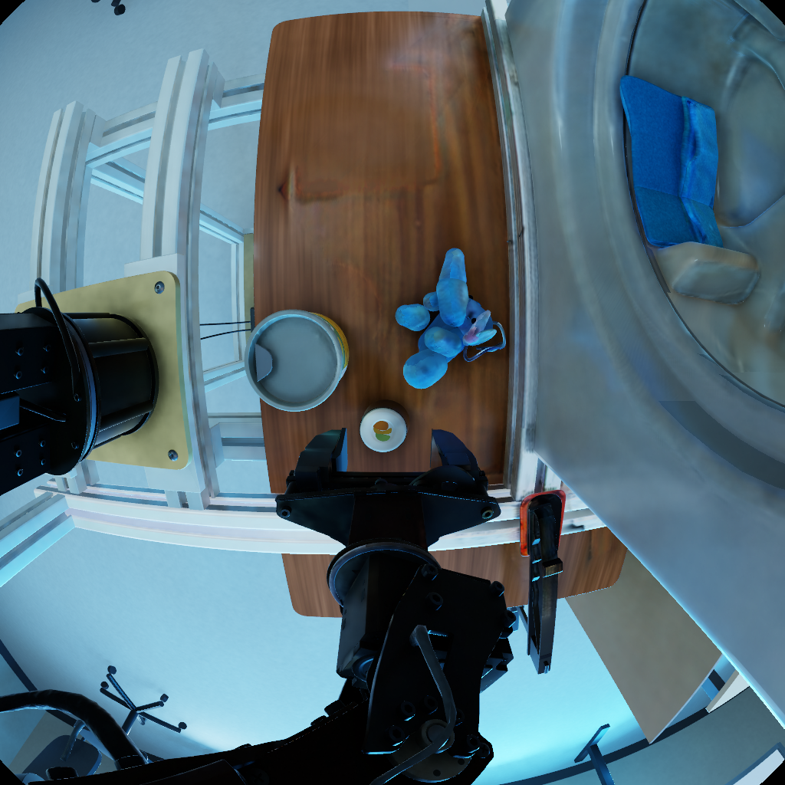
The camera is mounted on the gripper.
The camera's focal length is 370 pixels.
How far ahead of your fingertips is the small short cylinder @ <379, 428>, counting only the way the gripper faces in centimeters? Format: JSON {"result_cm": 4.9}
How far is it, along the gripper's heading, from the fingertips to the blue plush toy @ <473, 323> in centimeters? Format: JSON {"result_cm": 4.3}
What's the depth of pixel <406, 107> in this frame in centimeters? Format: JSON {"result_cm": 24.4}
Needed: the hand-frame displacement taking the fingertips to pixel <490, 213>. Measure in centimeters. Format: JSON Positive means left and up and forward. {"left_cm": -8.0, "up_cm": 15.2, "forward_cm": 9.7}
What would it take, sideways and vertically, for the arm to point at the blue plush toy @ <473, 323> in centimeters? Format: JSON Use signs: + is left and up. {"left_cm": -5.5, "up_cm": 6.8}
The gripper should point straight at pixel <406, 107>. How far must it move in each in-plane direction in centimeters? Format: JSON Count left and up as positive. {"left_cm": -1.4, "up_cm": 24.7}
